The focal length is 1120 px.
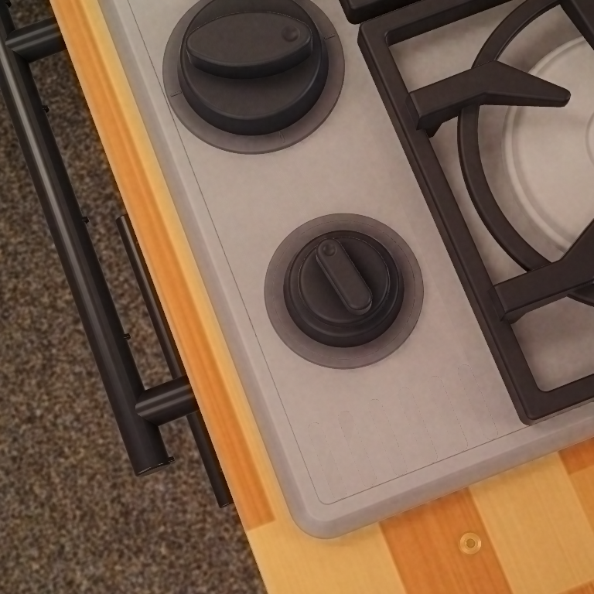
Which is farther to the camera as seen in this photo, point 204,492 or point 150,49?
point 204,492

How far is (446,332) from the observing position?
33.6 centimetres

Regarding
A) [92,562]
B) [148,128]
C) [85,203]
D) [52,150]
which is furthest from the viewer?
[85,203]

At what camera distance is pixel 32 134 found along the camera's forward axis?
0.426 meters

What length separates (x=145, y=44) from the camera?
1.185ft

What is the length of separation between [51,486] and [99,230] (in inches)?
8.23

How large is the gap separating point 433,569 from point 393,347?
0.220 ft

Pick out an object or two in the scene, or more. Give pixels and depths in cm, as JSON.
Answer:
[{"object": "knob", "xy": [319, 283], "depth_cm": 32.6}]

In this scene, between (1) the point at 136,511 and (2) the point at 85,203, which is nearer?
(1) the point at 136,511

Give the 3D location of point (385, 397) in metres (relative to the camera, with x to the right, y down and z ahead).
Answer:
(0.026, 0.030, 0.333)

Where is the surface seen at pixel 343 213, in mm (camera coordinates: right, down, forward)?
(14, -26, 346)

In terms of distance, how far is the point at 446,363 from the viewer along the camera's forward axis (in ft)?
1.097

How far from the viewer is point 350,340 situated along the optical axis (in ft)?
1.081

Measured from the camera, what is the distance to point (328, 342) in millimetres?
332

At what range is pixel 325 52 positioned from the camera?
0.351 meters

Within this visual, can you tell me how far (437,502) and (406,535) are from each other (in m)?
0.014

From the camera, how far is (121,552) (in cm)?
85.9

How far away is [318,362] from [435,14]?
115 mm
